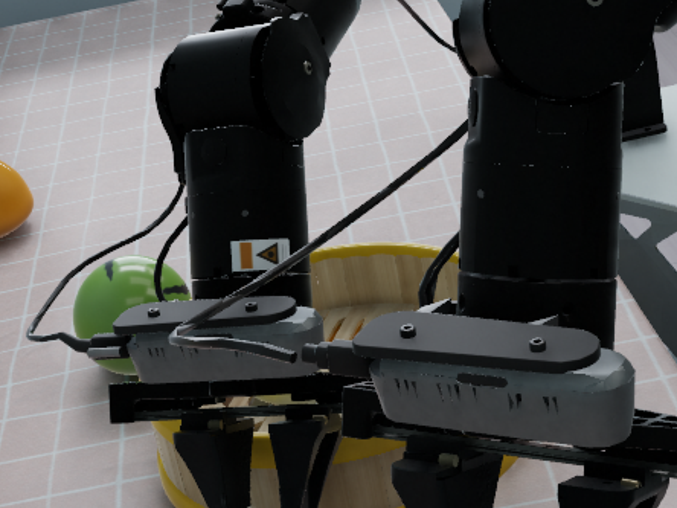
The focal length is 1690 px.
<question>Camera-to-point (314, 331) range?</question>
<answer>~71.0cm</answer>
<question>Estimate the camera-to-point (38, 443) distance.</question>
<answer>~101.7cm</answer>
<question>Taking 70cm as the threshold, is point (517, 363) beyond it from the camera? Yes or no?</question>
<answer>No</answer>
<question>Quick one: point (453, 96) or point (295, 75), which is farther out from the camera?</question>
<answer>Point (453, 96)</answer>
